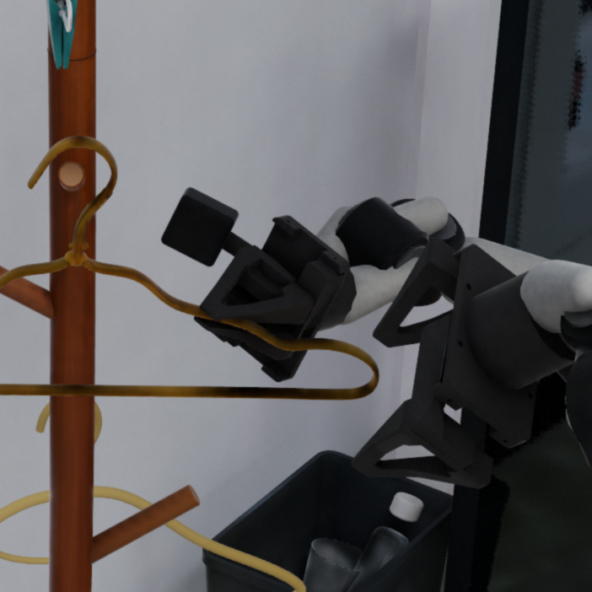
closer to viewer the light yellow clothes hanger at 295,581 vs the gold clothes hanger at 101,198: the gold clothes hanger
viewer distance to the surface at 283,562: 11.1 ft
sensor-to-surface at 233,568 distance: 10.5 ft
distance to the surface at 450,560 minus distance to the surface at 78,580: 3.2 ft
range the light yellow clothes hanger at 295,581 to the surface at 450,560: 2.8 ft
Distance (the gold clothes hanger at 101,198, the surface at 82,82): 0.3 ft
